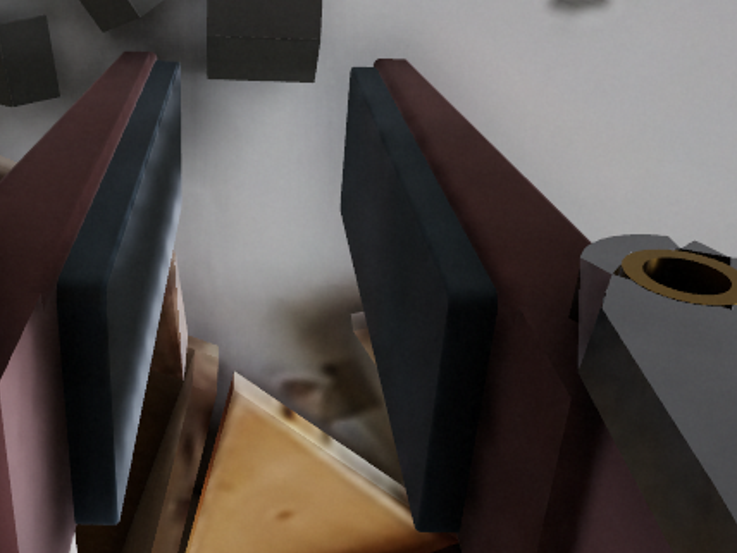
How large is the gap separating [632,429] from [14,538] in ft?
0.099

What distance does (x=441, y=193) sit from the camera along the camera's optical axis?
6.8 cm

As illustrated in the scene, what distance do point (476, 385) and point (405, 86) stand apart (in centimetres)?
4.7

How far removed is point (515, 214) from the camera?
6.3 centimetres

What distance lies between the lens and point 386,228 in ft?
0.250

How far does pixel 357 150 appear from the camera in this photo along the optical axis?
9.7cm

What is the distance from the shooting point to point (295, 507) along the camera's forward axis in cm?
15.0

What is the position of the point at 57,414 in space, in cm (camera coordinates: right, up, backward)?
(-1.9, -0.9, -5.1)

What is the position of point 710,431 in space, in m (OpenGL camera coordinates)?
(0.012, -0.006, -0.033)

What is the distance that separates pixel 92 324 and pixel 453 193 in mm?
30

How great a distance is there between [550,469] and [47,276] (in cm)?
3.0

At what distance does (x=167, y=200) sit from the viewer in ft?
0.295

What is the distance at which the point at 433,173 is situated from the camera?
2.84 inches

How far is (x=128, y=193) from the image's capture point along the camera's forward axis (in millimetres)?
63
